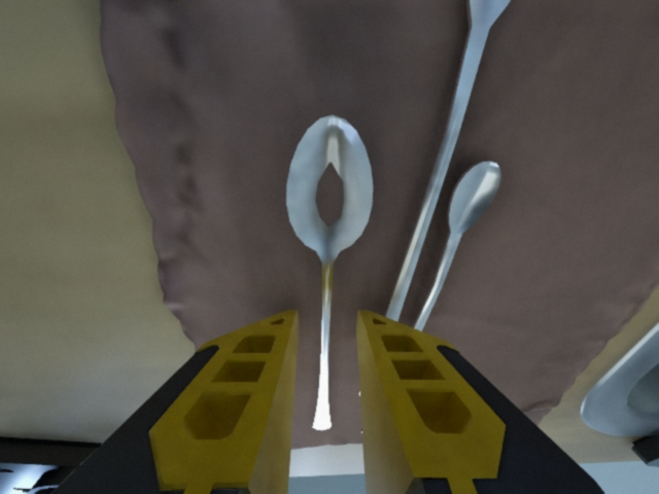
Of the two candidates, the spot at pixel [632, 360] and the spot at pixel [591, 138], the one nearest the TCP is the spot at pixel [591, 138].
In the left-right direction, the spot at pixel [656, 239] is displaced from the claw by 5 in right.
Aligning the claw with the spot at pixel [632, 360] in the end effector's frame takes 7 in right and 2 in down.
